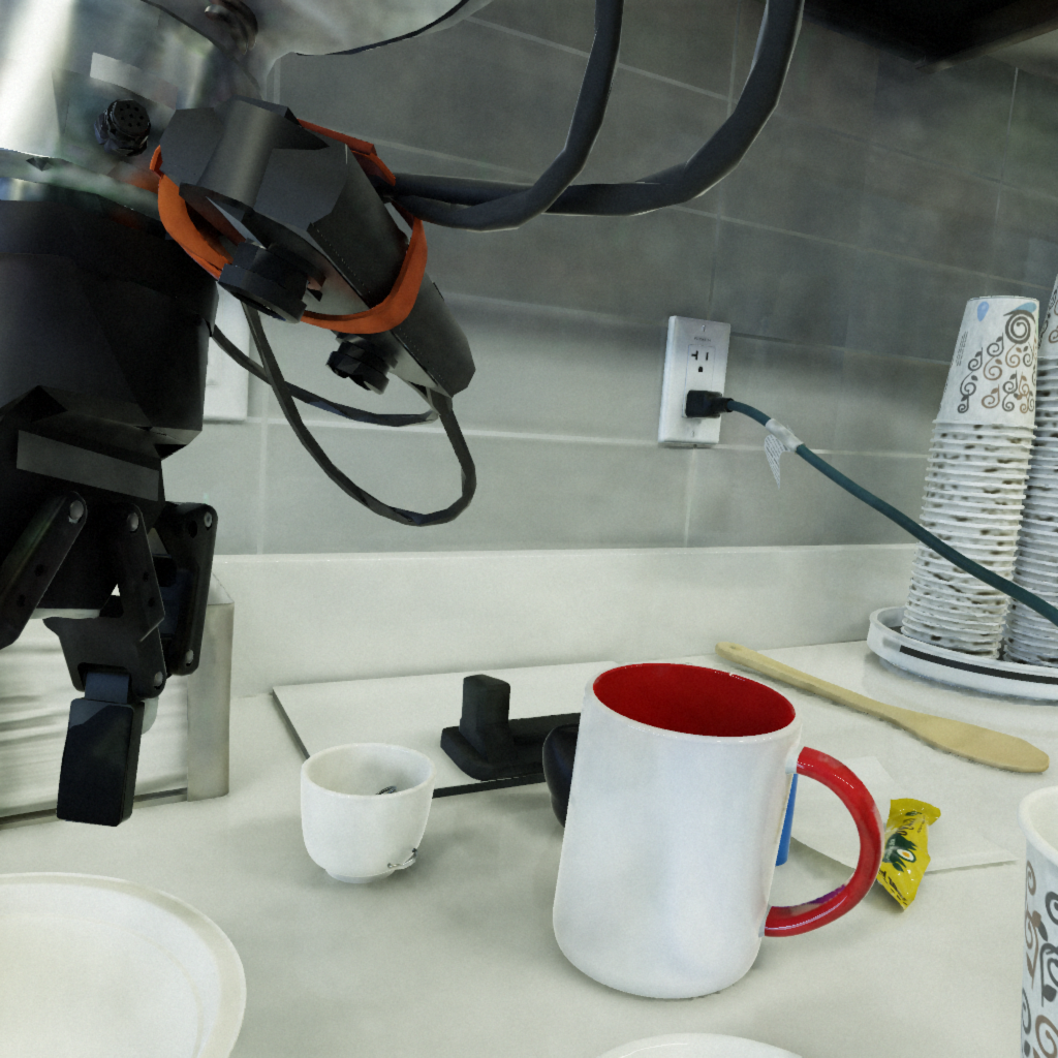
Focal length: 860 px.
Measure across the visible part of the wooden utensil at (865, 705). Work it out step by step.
Actual size ≈ 27.2 cm
Edge pixels: (727, 659), (1048, 766)
Apparent size = √((1048 - 727)² + (766 - 659)²) = 338 px
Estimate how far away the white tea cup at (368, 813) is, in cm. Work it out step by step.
Actual size ≈ 6.8 cm
Edge pixels: (368, 743), (368, 882)
Apparent size = 882 - 743 = 139 px
Distance from the camera = focal length × actual size / apparent size = 860 × 6.8 / 139 = 42.1 cm
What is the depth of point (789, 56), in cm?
11.5
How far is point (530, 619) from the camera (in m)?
0.743
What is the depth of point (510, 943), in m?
0.364
